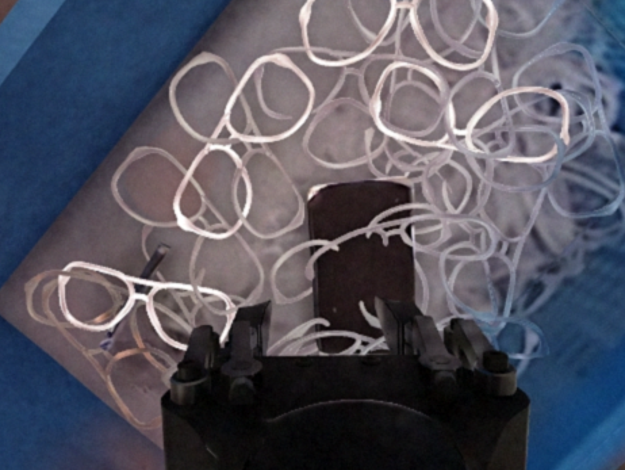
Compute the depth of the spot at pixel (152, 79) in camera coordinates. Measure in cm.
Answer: 38.7 centimeters.
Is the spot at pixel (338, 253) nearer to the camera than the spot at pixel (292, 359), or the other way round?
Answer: The spot at pixel (292, 359).
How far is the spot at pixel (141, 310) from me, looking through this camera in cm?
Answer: 38.5 centimeters.
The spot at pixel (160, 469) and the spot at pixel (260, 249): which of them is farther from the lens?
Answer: The spot at pixel (160, 469).
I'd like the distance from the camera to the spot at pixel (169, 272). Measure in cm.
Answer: 37.5 centimeters.
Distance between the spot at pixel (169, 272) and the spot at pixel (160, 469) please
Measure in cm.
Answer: 19.9 centimeters.
